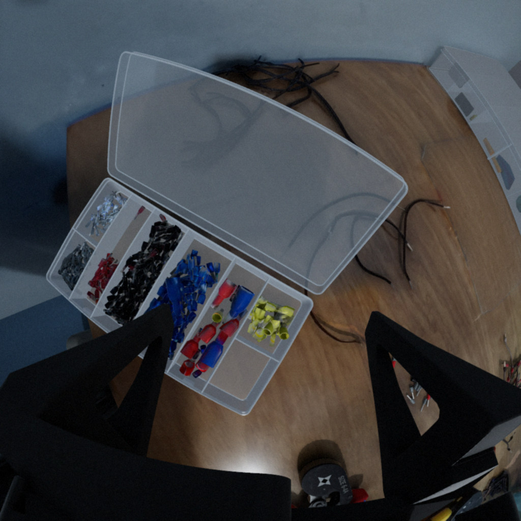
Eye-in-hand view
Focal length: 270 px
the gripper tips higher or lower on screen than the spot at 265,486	higher
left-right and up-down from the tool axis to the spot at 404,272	right by 12.6 cm, down by 4.4 cm
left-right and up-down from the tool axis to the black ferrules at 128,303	left by 11.0 cm, down by 4.5 cm
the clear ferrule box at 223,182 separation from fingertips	10.3 cm
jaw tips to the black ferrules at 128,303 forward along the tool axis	5.8 cm
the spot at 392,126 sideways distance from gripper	right by 14.0 cm
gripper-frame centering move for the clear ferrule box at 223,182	left by 3.3 cm, up by 3.8 cm
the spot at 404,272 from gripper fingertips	17.3 cm
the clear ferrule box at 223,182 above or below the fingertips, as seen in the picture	above
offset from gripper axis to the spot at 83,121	left by 21.3 cm, up by 10.0 cm
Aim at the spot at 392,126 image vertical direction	up
